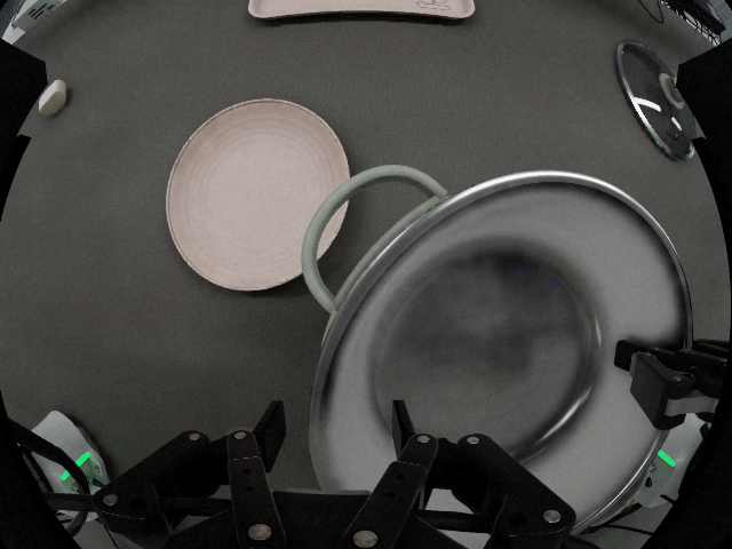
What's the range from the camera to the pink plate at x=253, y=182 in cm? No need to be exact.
roughly 31 cm
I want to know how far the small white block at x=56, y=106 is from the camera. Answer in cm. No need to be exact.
roughly 29 cm
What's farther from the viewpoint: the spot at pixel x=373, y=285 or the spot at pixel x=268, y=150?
the spot at pixel x=268, y=150
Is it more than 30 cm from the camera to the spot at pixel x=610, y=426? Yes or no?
no
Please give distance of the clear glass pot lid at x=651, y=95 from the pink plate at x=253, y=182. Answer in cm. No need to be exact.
roughly 62 cm
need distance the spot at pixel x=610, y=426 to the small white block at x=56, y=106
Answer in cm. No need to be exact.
roughly 85 cm
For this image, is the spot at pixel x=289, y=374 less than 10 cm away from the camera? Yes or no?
no
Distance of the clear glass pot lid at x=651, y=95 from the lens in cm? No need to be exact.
roughly 29 cm
